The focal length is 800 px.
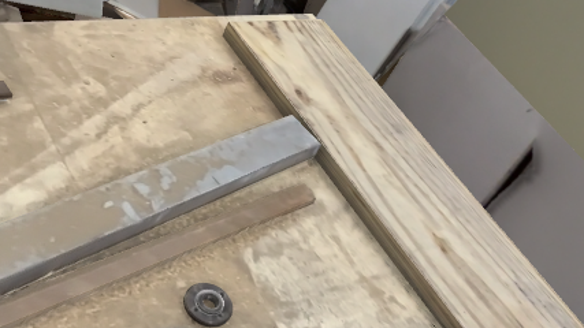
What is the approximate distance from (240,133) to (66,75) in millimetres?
178

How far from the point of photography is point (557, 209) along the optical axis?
2.026 m

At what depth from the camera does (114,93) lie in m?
0.771

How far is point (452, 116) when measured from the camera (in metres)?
2.206

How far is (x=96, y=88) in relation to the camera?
76.6 centimetres

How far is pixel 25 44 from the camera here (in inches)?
30.25

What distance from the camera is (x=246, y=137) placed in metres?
0.770

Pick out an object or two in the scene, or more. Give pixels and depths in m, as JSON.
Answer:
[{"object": "dark round flange nut", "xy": [192, 297], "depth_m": 0.630}, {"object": "long wooden board", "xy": [371, 159], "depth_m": 0.828}, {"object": "long brown wooden stick", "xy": [110, 274], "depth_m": 0.608}, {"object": "long grey metal bar", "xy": [111, 216], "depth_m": 0.632}]

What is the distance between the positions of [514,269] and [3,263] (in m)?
0.489

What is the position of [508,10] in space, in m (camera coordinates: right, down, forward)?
(0.686, -0.489, 2.554)

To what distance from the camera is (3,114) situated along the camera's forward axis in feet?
2.272

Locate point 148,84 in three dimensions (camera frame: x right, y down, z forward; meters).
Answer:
(-0.145, -0.081, 0.802)

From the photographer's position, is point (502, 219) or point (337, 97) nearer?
point (337, 97)

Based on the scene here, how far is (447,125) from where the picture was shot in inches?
86.89

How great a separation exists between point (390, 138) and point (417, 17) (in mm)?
1474

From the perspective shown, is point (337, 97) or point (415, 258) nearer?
point (415, 258)

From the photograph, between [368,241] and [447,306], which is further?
[368,241]

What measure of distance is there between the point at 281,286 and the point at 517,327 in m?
0.229
